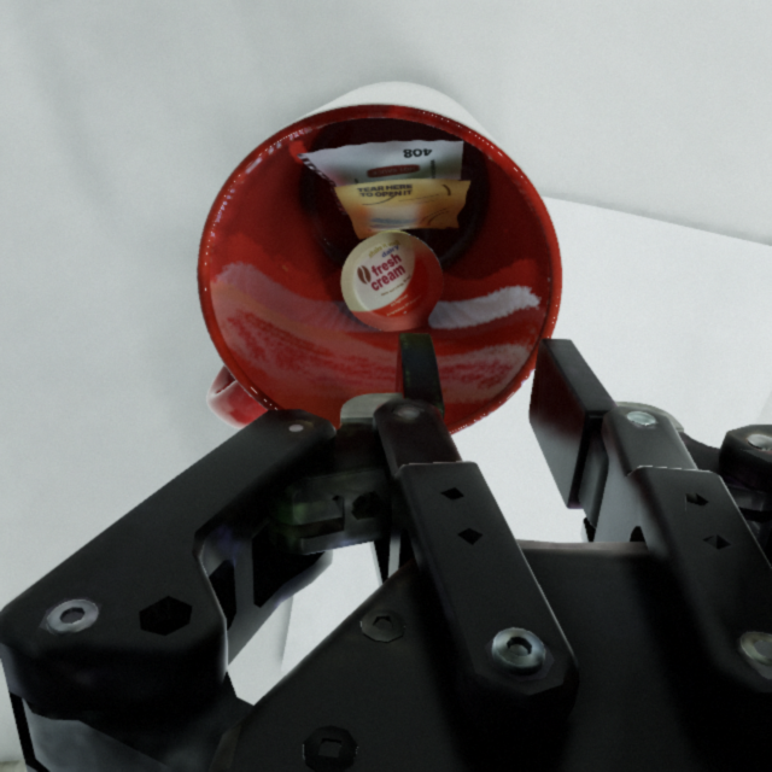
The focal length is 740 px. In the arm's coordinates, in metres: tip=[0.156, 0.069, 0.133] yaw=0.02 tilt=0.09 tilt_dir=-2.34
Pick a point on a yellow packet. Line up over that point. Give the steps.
Yellow packet: pixel (382, 214)
Where the gripper would land: (457, 226)
Error right in the image ≈ -0.026 m
Error up in the image ≈ 0.013 m
Image right, in the arm's axes = (cos(yaw), sin(yaw)) = (cos(0.02), sin(0.02)) = (1.000, 0.020)
Image up, in the arm's axes = (-sin(yaw), cos(yaw)) = (-0.020, 1.000)
Move = error right × image right + error up × image up = -0.026 × (1.000, 0.020) + 0.013 × (-0.020, 1.000) = (-0.026, 0.012) m
New position = tip + move = (0.156, 0.069) + (-0.026, 0.012) = (0.130, 0.081) m
Length of the move = √((-0.026)² + 0.012²) = 0.029 m
Lined up before the move (within 0.02 m)? 0.029 ≥ 0.02, so no
